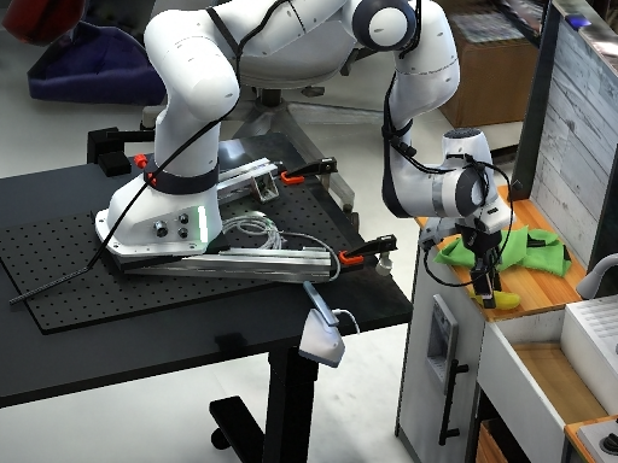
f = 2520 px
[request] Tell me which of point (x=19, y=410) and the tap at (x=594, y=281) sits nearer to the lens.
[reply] The tap at (x=594, y=281)
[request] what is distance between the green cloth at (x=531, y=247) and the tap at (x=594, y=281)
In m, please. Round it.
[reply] Approx. 0.3 m
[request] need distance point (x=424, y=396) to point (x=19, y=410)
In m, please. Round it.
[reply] Approx. 0.9 m
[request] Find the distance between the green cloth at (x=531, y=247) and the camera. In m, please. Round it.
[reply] Approx. 4.9 m
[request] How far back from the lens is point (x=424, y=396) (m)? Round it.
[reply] Approx. 5.1 m
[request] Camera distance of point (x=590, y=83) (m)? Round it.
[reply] Approx. 4.7 m
